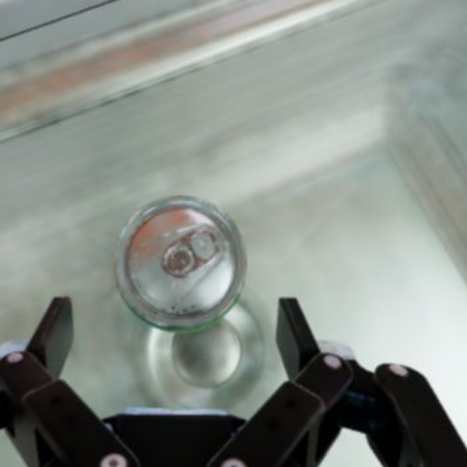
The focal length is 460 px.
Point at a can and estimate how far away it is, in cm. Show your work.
Location: (195, 246)
Opposite edges: (180, 196), (180, 333)
Apparent span = 333 - 196 = 137 px
Physical span ≈ 5.6 cm
Distance from the camera = focal length * physical span / apparent span = 460 * 5.6 / 137 = 18.8 cm
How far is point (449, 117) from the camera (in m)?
0.293
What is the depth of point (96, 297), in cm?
28.0
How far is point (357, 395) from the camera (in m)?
0.138
